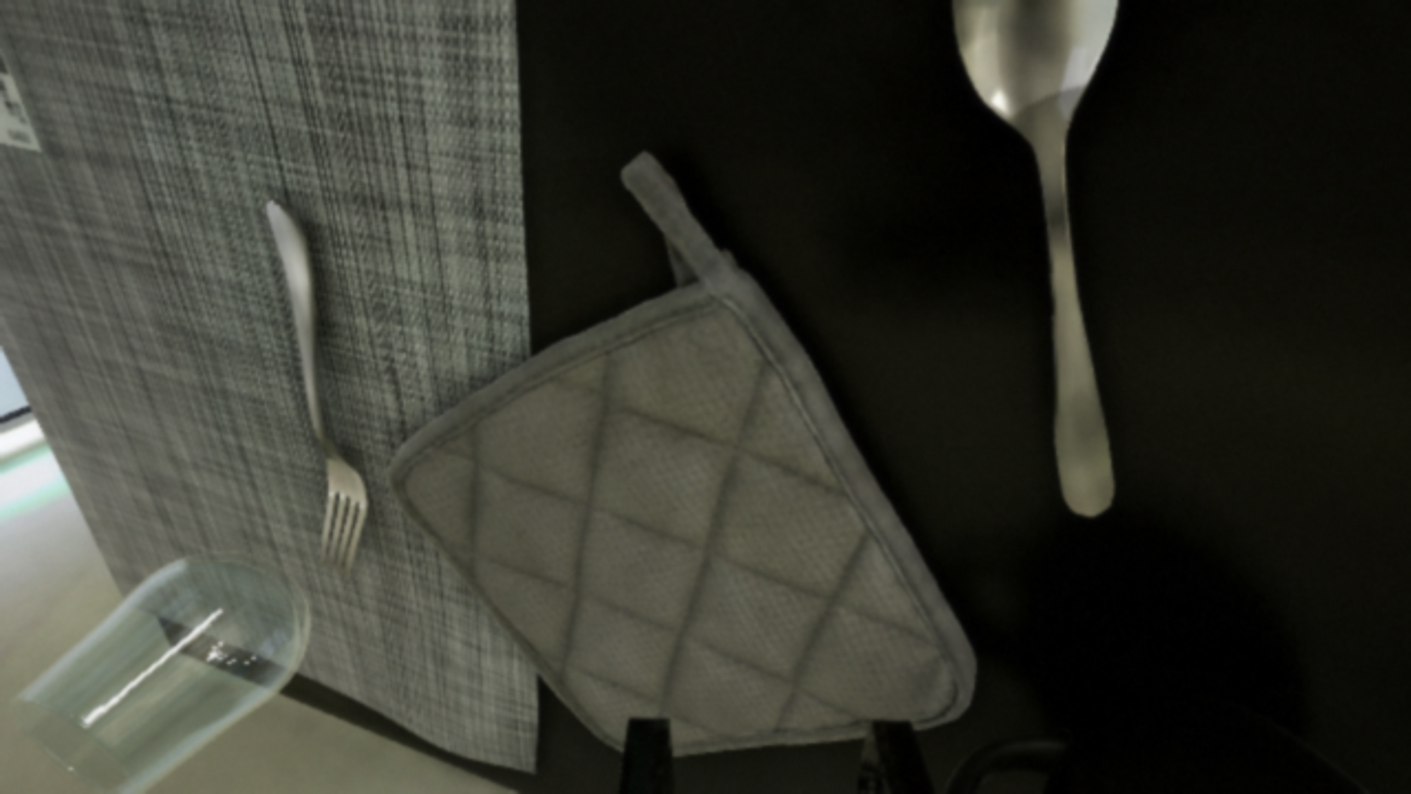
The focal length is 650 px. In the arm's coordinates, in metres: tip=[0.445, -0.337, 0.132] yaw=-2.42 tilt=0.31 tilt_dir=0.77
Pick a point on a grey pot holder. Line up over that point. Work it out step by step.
Grey pot holder: at (669, 548)
Going straight down, the gripper lands at: (849, 409)
Gap right in the image: about -0.064 m
Gap up in the image: about -0.070 m
Image right, in the arm's axes = (cos(yaw), sin(yaw)) = (cos(-2.42), sin(-2.42)) = (-0.751, -0.661)
Image up, in the arm's axes = (-sin(yaw), cos(yaw)) = (0.661, -0.751)
Move = gap right * image right + gap up * image up = -0.064 * (-0.751, -0.661) + (-0.070) * (0.661, -0.751) = (0.002, 0.095) m
Target = tip + move = (0.445, -0.337) + (0.002, 0.095) = (0.447, -0.242) m
Distance to move = sqrt(0.002^2 + 0.095^2) = 0.095 m
Already lined up (within 0.02 m)? 0.095 >= 0.02, so no
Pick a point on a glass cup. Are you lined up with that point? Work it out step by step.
Glass cup: at (168, 627)
Going straight down, the gripper lands at: (849, 409)
Gap right in the image: about -0.300 m
Gap up in the image: about -0.134 m
Image right, in the arm's axes = (cos(yaw), sin(yaw)) = (cos(-2.42), sin(-2.42)) = (-0.751, -0.661)
Image up, in the arm's axes = (-sin(yaw), cos(yaw)) = (0.661, -0.751)
Move = gap right * image right + gap up * image up = -0.300 * (-0.751, -0.661) + (-0.134) * (0.661, -0.751) = (0.137, 0.299) m
Target = tip + move = (0.445, -0.337) + (0.137, 0.299) = (0.582, -0.038) m
Distance to move = sqrt(0.137^2 + 0.299^2) = 0.329 m
Lined up (within 0.02 m)? 0.329 >= 0.02, so no
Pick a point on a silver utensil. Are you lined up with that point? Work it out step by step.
Silver utensil: at (1004, 43)
Going straight down, the gripper lands at: (849, 409)
Gap right in the image: about 0.027 m
Gap up in the image: about 0.109 m
Image right, in the arm's axes = (cos(yaw), sin(yaw)) = (cos(-2.42), sin(-2.42)) = (-0.751, -0.661)
Image up, in the arm's axes = (-sin(yaw), cos(yaw)) = (0.661, -0.751)
Move = gap right * image right + gap up * image up = 0.027 * (-0.751, -0.661) + 0.109 * (0.661, -0.751) = (0.052, -0.100) m
Target = tip + move = (0.445, -0.337) + (0.052, -0.100) = (0.497, -0.437) m
Distance to move = sqrt(0.052^2 + (-0.100)^2) = 0.113 m
Lined up (within 0.02 m)? 0.113 >= 0.02, so no
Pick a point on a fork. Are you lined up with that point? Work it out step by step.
Fork: at (338, 464)
Going straight down, the gripper lands at: (849, 409)
Gap right in the image: about -0.235 m
Gap up in the image: about -0.067 m
Image right, in the arm's axes = (cos(yaw), sin(yaw)) = (cos(-2.42), sin(-2.42)) = (-0.751, -0.661)
Image up, in the arm's axes = (-sin(yaw), cos(yaw)) = (0.661, -0.751)
Move = gap right * image right + gap up * image up = -0.235 * (-0.751, -0.661) + (-0.067) * (0.661, -0.751) = (0.132, 0.206) m
Target = tip + move = (0.445, -0.337) + (0.132, 0.206) = (0.577, -0.131) m
Distance to move = sqrt(0.132^2 + 0.206^2) = 0.245 m
Lined up (within 0.02 m)? 0.245 >= 0.02, so no
